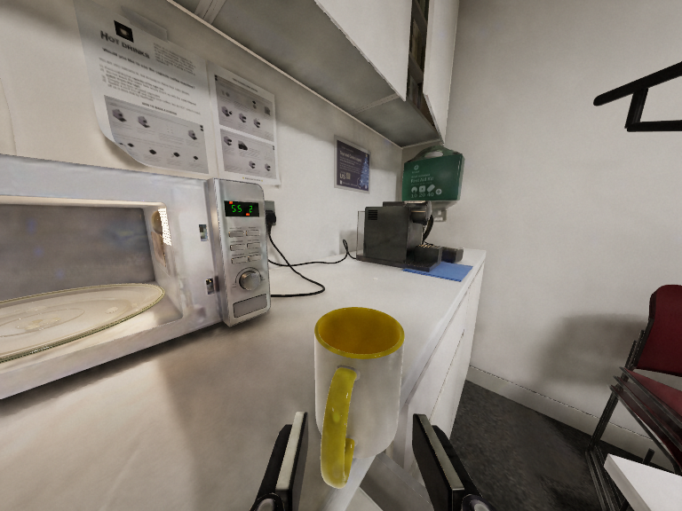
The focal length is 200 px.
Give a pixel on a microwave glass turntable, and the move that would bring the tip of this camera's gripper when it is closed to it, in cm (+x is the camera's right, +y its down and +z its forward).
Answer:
(19, 319), offset (-46.4, -0.6, 16.3)

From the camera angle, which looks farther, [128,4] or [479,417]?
[479,417]

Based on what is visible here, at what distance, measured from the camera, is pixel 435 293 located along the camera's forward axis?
20.49 inches

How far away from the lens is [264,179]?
0.663 m

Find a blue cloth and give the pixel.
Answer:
(458, 275)

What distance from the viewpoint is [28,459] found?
0.525ft

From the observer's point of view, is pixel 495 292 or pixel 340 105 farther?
pixel 495 292

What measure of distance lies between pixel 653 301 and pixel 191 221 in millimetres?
1436

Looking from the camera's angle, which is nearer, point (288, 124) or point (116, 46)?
point (116, 46)

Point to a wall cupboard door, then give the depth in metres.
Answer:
(440, 11), 0.762 metres

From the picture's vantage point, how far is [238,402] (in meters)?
0.211

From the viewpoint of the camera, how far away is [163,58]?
44.8 centimetres

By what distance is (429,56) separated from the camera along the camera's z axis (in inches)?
27.69

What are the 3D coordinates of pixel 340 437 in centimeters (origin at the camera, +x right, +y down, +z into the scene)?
(0.0, 10.8, 11.7)

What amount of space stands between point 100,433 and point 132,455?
49 millimetres

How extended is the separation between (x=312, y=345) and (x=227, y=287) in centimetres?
16.6

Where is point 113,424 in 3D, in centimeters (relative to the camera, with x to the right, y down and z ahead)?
(-21.6, 16.1, 18.8)

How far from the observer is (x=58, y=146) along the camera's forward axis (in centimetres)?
36.0

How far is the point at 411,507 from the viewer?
0.241m

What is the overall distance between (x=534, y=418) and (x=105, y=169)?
1.898 m

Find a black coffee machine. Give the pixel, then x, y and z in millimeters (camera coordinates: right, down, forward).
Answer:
(385,233), at (177, -86, 778)
